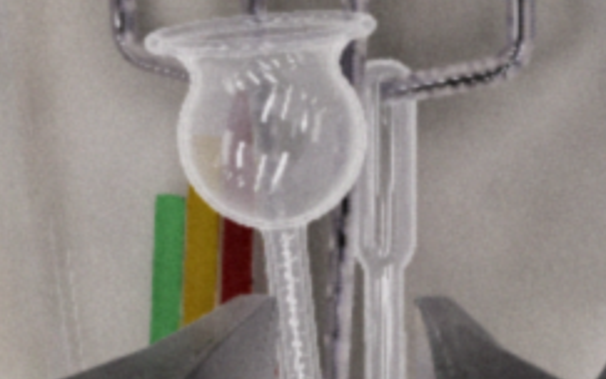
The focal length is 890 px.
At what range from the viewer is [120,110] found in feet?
0.573

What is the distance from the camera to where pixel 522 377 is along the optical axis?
0.263ft

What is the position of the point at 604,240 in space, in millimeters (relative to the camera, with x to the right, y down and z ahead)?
(57, 10, 164)

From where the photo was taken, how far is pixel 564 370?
0.558 feet

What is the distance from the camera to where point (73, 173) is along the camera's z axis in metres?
0.179

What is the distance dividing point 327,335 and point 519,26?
6.6cm

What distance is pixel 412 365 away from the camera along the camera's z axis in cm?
17.5

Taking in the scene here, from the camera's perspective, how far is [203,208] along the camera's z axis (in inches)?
6.83

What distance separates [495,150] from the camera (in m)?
0.164

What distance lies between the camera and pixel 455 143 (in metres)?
0.164

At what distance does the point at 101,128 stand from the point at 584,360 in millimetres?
104

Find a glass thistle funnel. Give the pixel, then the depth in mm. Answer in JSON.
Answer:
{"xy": [288, 160], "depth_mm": 129}

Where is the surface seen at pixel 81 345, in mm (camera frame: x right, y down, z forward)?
(-44, 31, 186)
